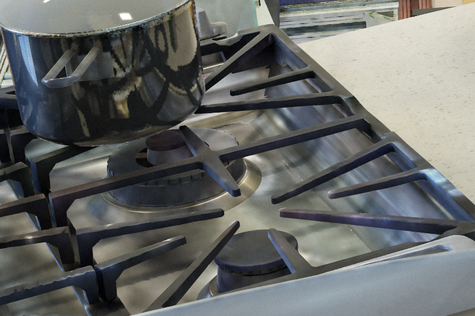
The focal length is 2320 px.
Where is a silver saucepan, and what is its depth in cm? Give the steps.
Location: (49, 76)
Edges: (15, 91), (202, 65)
Span in the image = sqrt((202 - 15)^2 + (91 - 65)^2) = 189 px
True span: about 15.5 cm
Depth = focal length * true span / span in the image = 2320 * 15.5 / 189 = 190.3 cm
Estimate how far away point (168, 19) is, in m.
1.866
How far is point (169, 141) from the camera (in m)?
1.958
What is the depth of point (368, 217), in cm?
171.3
